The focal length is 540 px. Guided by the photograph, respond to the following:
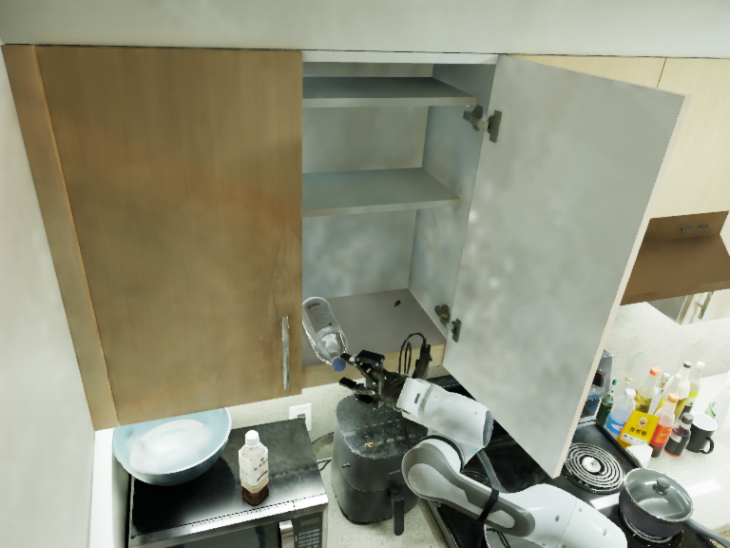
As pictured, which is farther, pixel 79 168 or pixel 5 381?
pixel 79 168

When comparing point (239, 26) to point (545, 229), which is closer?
point (239, 26)

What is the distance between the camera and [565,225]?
3.194 ft

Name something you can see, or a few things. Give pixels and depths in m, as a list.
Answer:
- closed cabinet door (203, 283): 1.067 m
- open cabinet door (527, 255): 1.073 m
- saucepan (637, 514): 1.608 m
- water bottle (327, 329): 1.277 m

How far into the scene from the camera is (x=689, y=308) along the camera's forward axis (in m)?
1.62

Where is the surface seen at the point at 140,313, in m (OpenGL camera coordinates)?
(-0.440, -0.077, -1.054)

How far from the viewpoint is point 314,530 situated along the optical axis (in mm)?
1415

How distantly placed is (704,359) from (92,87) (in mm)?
2495

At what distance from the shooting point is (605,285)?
0.92m

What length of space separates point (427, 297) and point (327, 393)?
488mm

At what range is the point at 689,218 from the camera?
142.7 cm

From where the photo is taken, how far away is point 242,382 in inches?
47.96

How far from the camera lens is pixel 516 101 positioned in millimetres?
1030

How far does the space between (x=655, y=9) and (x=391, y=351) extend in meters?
0.94

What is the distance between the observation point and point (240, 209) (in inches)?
40.01

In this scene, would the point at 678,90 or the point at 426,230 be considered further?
the point at 426,230

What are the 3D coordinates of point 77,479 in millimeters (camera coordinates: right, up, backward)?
(-514, -366, -962)

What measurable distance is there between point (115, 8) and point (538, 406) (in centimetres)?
104.4
